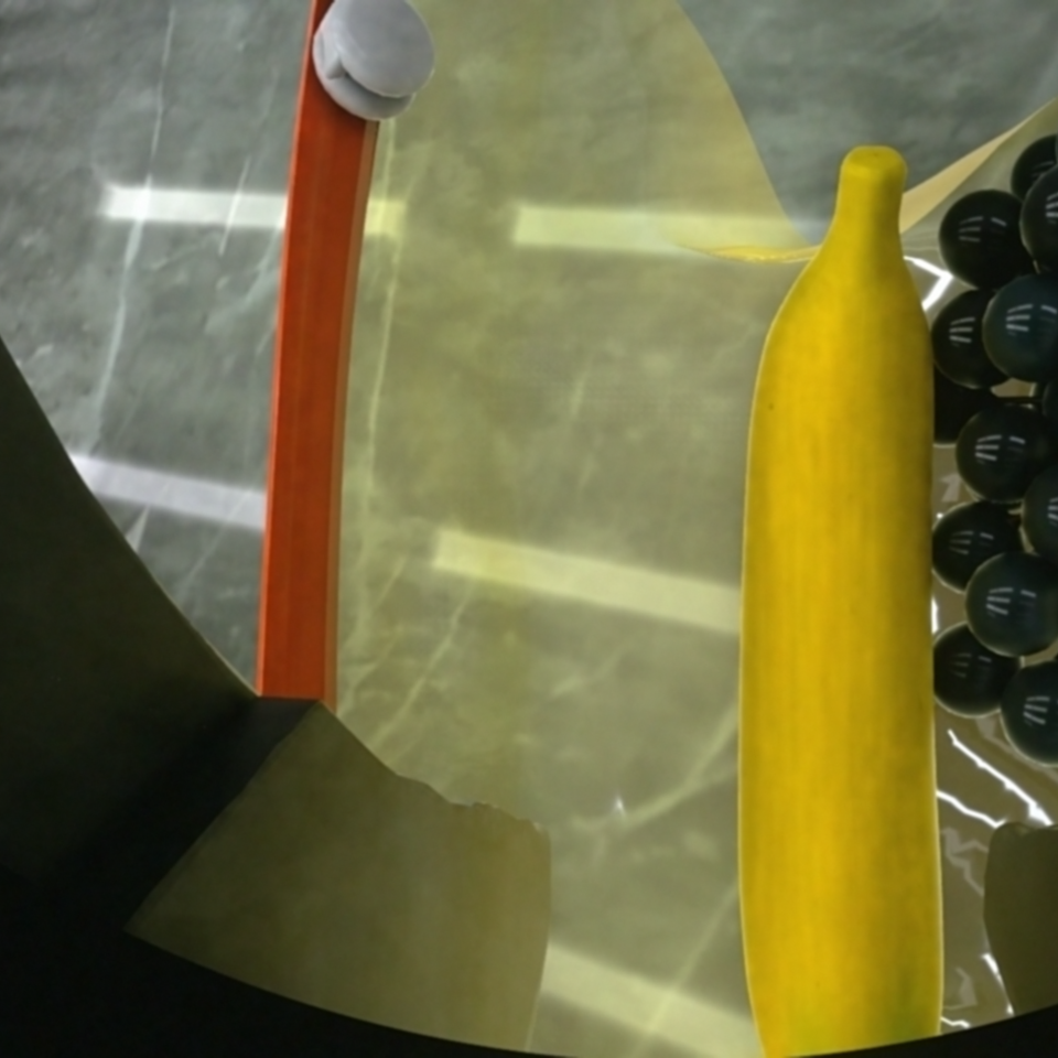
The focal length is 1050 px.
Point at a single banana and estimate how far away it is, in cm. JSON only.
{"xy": [806, 765], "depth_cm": 18.1}
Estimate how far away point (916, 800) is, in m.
0.183
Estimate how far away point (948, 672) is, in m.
0.205
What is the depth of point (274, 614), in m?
0.137
